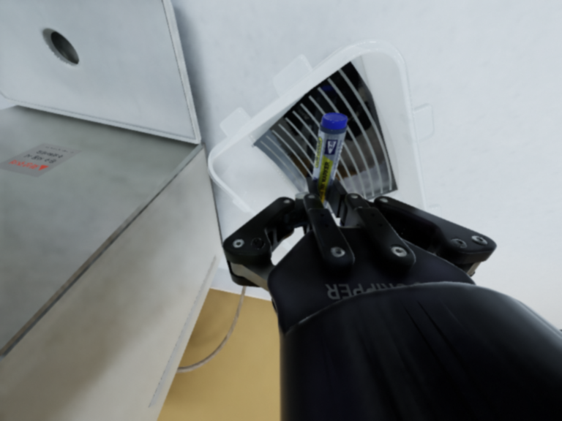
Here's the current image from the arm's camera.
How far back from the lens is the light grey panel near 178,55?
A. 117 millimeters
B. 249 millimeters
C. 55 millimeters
A
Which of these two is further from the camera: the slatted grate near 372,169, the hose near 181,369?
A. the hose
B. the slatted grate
A
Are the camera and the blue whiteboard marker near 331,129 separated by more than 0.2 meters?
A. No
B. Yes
A
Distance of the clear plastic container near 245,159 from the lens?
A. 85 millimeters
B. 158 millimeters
B
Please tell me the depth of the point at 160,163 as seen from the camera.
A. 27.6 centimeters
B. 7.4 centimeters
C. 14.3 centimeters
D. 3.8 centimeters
C
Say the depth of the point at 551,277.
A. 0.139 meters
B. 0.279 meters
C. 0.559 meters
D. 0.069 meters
B
